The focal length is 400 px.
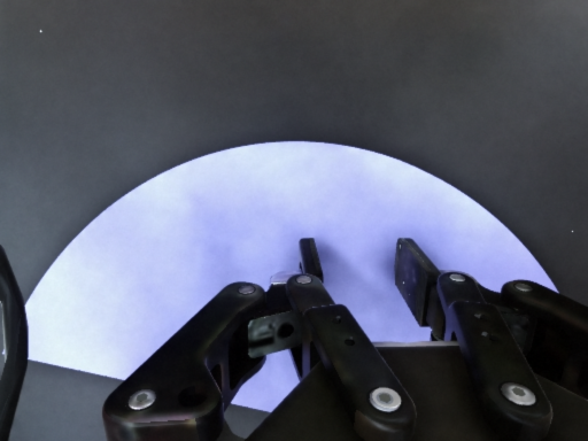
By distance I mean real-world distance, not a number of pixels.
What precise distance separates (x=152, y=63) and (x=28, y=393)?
0.159 meters

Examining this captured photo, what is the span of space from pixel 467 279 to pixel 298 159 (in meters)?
0.091

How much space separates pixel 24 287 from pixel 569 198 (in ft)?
0.830

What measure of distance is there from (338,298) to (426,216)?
5.5 cm

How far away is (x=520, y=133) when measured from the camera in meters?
0.193

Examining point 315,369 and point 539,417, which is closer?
point 539,417

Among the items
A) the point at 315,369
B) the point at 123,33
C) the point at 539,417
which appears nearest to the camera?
the point at 539,417

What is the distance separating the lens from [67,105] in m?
0.191

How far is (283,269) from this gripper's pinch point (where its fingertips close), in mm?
32

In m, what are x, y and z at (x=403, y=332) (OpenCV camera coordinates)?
(0.048, 0.049, 0.174)

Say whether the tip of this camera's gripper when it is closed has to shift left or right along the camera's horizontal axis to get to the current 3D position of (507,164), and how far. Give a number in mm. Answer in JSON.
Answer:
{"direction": "right", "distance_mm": 74}

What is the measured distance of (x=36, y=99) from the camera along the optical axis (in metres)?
0.191

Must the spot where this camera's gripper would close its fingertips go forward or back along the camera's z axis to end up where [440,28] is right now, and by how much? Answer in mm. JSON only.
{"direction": "forward", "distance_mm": 24}

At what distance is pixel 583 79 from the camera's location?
0.198 metres

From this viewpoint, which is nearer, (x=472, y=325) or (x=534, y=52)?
(x=472, y=325)

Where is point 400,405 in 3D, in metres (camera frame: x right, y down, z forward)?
(0.020, 0.034, 0.074)

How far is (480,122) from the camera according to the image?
193 millimetres

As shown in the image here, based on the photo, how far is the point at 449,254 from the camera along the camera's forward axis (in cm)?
17.9

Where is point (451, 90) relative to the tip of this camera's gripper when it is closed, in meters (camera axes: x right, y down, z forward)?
(0.050, -0.081, 0.019)

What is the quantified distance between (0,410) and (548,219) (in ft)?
0.698

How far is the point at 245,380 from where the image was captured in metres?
0.121

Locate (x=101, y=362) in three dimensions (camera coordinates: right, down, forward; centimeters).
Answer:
(-8.2, 6.0, 17.0)

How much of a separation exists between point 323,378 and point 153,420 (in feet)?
0.119

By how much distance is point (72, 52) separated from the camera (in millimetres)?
195

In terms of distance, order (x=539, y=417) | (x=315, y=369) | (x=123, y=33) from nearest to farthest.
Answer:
(x=539, y=417) < (x=315, y=369) < (x=123, y=33)

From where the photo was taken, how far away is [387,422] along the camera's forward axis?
71 mm

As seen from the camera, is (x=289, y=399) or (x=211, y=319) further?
(x=211, y=319)
